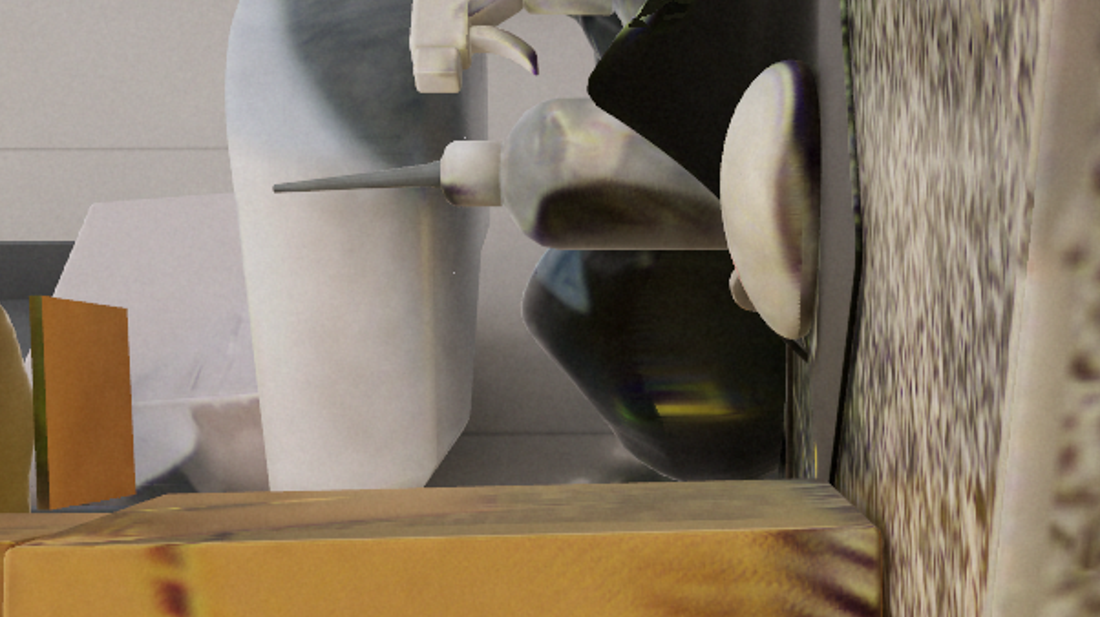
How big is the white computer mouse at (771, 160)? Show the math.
Actual size ≈ 8.6 cm
Edge pixels: (771, 66), (771, 326)
Size in the image = 326 - 66 = 260 px
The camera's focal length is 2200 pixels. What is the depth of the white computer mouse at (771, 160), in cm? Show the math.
Depth = focal length · actual size / size in the image = 2200 · 8.6 / 260 = 72.8 cm
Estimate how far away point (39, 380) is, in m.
0.514
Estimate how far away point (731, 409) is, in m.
0.913
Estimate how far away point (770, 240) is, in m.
0.698
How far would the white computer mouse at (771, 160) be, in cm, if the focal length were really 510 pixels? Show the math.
Depth = focal length · actual size / size in the image = 510 · 8.6 / 260 = 16.9 cm
